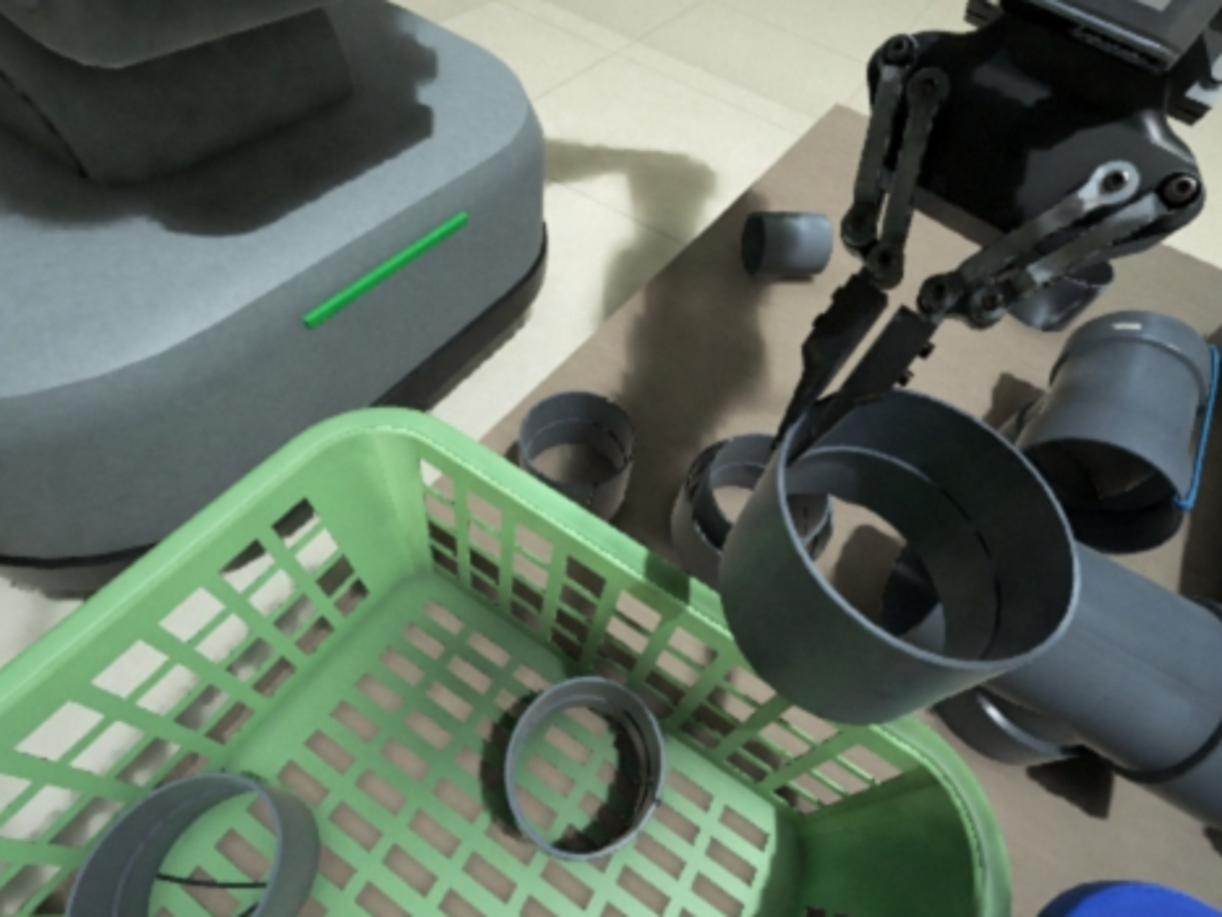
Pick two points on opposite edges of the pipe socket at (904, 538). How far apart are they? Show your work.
Actual size: about 11.4 cm
Opposite edges: (725, 619), (1041, 477)
Size in pixels = sqrt((1041 - 725)^2 + (619 - 477)^2) = 346 px
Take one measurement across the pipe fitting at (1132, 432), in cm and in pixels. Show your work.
Actual size: about 14.1 cm
Opposite edges: (1050, 371), (1198, 482)
Size in pixels = sqrt((1198 - 1050)^2 + (482 - 371)^2) = 185 px
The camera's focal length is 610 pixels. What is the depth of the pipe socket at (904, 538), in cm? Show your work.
Distance = focal length * actual size / size in pixels = 610 * 11.4 / 346 = 20.1 cm
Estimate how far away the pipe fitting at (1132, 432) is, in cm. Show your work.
Distance = focal length * actual size / size in pixels = 610 * 14.1 / 185 = 46.5 cm
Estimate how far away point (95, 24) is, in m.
0.27
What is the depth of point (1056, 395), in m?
0.46
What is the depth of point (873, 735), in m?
0.24
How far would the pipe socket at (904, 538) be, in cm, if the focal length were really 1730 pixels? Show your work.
Distance = focal length * actual size / size in pixels = 1730 * 11.4 / 346 = 57.0 cm
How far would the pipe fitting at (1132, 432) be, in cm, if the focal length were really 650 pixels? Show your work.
Distance = focal length * actual size / size in pixels = 650 * 14.1 / 185 = 49.5 cm
